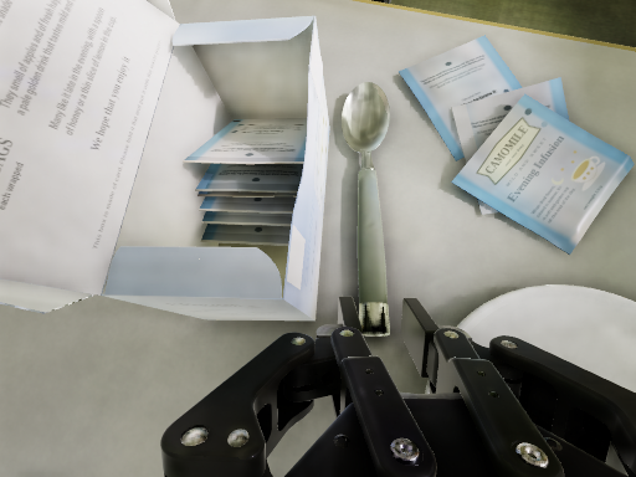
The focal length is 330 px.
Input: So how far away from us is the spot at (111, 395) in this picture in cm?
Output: around 18.6 cm
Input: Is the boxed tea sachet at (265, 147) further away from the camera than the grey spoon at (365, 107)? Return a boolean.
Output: false
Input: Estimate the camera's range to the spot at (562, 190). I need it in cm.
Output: around 18.6 cm
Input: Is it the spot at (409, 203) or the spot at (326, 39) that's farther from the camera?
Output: the spot at (326, 39)
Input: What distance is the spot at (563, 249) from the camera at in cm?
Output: around 18.2 cm
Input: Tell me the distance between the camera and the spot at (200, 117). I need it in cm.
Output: around 17.8 cm
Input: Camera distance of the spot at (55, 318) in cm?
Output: around 20.4 cm
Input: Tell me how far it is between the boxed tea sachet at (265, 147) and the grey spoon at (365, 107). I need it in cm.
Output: around 9.2 cm
